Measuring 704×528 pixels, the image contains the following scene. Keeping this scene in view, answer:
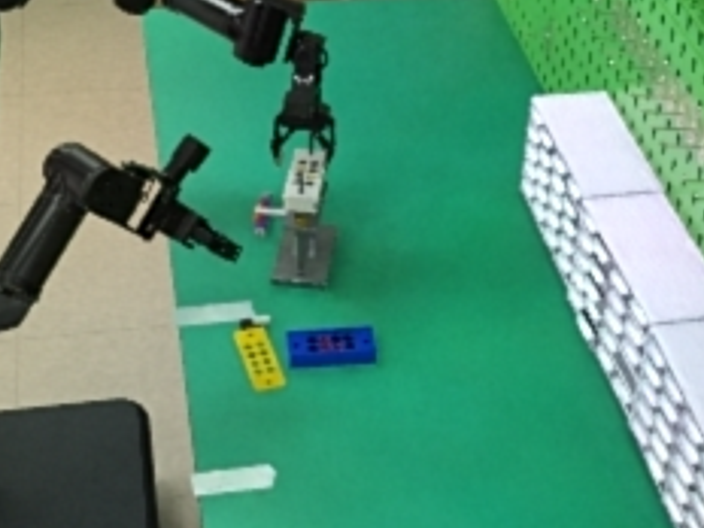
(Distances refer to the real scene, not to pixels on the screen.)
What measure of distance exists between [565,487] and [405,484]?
0.252 metres

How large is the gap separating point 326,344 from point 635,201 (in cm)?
58.9

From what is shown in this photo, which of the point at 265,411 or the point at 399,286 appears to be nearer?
the point at 265,411

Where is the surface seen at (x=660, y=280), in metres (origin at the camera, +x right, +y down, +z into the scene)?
(0.497, 0.027, 2.248)

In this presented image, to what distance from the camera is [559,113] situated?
2628mm

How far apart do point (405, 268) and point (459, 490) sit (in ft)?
1.796

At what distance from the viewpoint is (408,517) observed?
2.140m

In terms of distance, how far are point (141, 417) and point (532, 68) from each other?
3.862 feet

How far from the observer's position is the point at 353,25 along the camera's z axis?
3.313m

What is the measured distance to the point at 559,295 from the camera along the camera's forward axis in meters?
2.557

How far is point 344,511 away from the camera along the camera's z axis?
7.040 feet

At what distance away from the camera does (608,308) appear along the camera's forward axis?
2.342 m

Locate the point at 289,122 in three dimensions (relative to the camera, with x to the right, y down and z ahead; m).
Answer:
(-0.108, -0.246, 2.439)

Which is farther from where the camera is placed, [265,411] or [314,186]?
[314,186]

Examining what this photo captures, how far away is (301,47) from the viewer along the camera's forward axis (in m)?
2.363

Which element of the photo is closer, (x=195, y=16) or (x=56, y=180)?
(x=56, y=180)

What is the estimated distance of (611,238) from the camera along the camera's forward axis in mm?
2332
